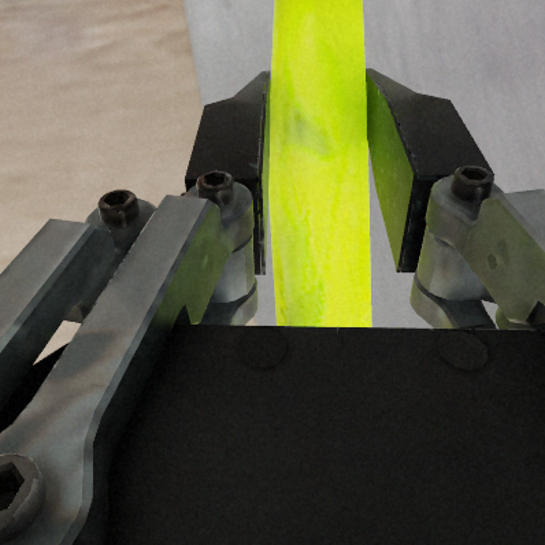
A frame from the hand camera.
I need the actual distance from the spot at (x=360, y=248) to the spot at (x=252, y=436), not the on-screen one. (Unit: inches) roughly 3.3 in
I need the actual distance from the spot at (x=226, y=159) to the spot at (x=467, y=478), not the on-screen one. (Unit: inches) roughly 2.2 in
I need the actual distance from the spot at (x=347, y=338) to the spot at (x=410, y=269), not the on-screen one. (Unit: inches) roughly 1.7 in
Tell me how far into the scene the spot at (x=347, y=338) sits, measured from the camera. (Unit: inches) Somewhere near 2.1 in.
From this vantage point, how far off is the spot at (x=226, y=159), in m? 0.082 m from the camera.
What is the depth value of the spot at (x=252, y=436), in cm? Approximately 4.5 cm.
